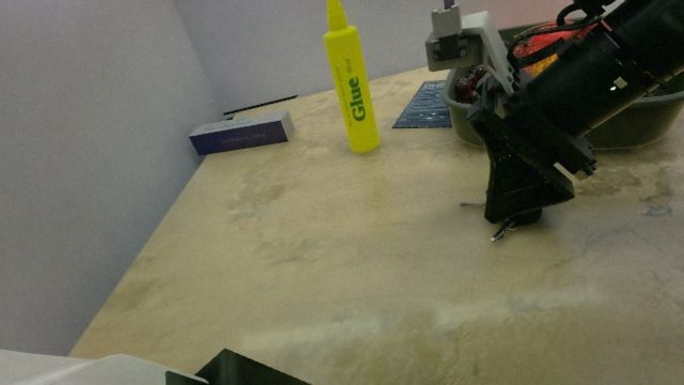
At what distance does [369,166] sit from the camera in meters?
0.464

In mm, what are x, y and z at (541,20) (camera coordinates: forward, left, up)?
(708, -422, 363)

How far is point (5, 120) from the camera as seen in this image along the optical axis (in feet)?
1.098

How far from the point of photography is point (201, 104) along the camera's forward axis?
0.727 m

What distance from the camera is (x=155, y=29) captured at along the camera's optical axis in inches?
24.15

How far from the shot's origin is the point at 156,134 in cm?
56.0

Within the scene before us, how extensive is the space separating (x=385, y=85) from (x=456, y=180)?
0.402m

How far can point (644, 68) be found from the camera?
0.692 ft

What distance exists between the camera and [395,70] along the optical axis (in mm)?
765

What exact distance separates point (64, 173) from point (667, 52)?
0.546 m

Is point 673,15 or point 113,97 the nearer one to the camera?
point 673,15

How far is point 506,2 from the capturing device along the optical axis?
68.9cm

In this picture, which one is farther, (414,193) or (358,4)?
(358,4)

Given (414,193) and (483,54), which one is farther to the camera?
(414,193)

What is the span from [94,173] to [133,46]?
9.67 inches

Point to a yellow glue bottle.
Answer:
(353, 67)

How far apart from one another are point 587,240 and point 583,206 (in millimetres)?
45

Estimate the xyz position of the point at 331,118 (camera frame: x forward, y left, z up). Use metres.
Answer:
(0.643, 0.020, 0.143)
